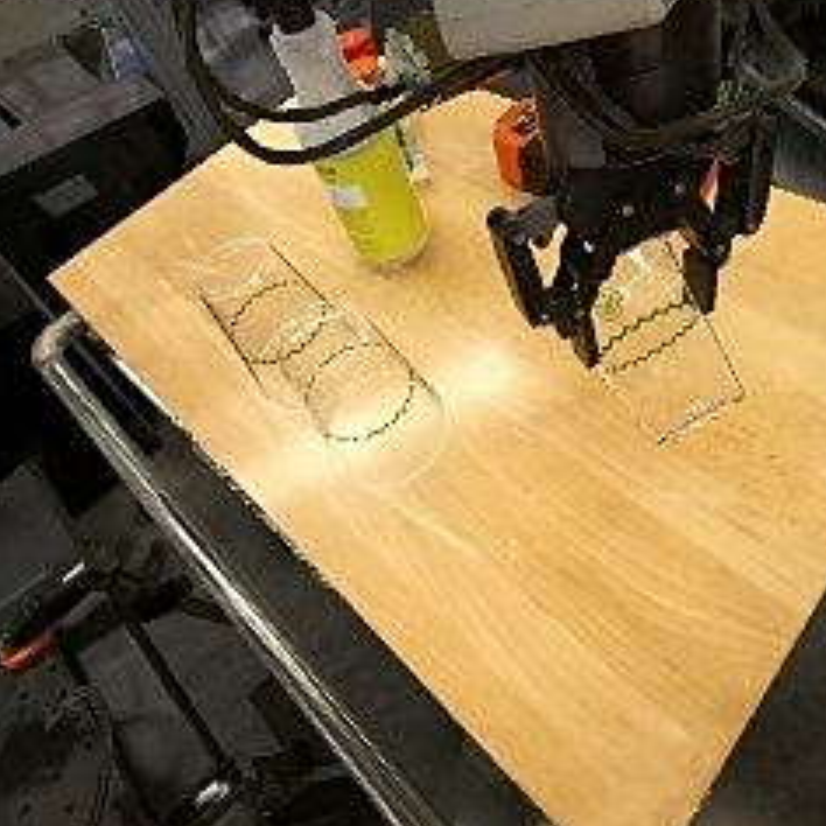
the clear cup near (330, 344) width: 69 millimetres.
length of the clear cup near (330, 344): 130 millimetres.
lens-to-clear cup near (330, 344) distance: 301 millimetres.
